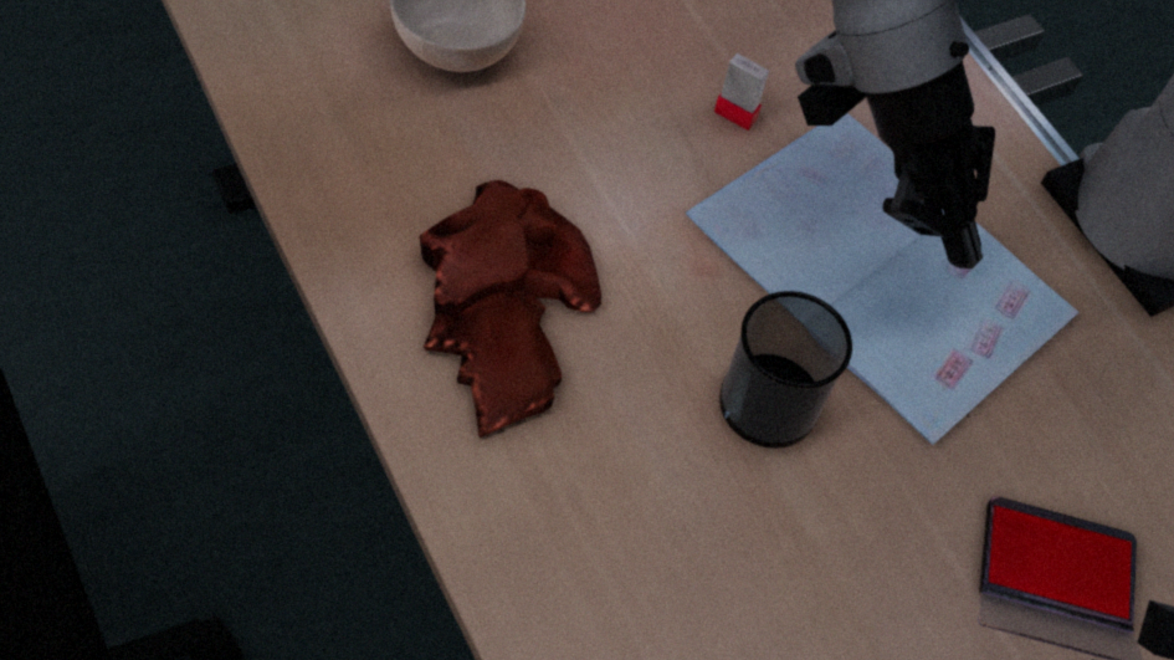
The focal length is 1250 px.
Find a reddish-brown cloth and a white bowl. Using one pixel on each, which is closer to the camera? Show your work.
Reddish-brown cloth: pixel (509, 366), depth ~ 97.6 cm
White bowl: pixel (476, 27), depth ~ 117.0 cm
Comparison: 97.6 < 117.0
Closer: reddish-brown cloth
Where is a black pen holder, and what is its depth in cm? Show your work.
Position in the image: (815, 352)
Edge pixels: (746, 439), (817, 298)
Apparent span = sqrt((817 - 746)**2 + (439 - 298)**2) = 158 px
Physical span ~ 12.7 cm
Distance = focal length * physical span / apparent span = 1250 * 12.7 / 158 = 100.5 cm
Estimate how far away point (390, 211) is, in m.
1.052
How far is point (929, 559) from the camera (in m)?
0.980
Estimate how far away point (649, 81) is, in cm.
118.7
